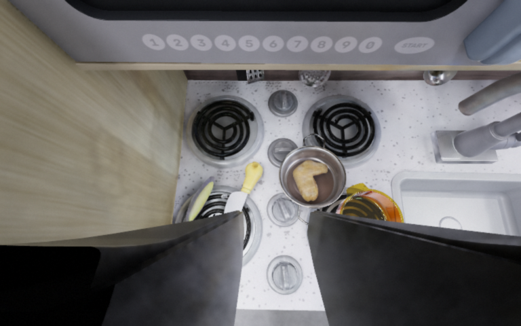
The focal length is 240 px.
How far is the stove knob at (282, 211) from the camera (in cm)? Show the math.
Physical span ≈ 3.7 cm
Edge pixels: (275, 219), (292, 202)
Apparent span = √((292 - 275)² + (219 - 202)²) = 24 px
Depth = focal length · physical span / apparent span = 240 · 3.7 / 24 = 37.0 cm
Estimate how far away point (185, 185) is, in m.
0.40
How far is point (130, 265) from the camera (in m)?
0.02
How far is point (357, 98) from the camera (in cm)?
44.2
